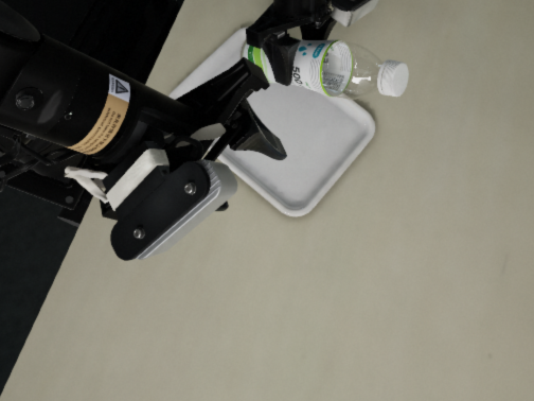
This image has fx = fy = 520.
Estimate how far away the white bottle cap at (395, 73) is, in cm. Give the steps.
True size ≈ 3.9 cm
Edges: (392, 96), (397, 61)
Size in pixels = √((397 - 392)² + (96 - 61)²) = 35 px
Distance from the camera = focal length × true size / size in pixels = 520 × 3.9 / 35 = 57.9 cm
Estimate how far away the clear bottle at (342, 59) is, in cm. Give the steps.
True size ≈ 6.7 cm
Edges: (336, 96), (346, 40)
Size in pixels = √((346 - 336)² + (96 - 40)²) = 57 px
Distance from the camera = focal length × true size / size in pixels = 520 × 6.7 / 57 = 61.1 cm
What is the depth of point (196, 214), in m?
0.292
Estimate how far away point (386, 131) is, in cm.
75.8
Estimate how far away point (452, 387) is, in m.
0.636
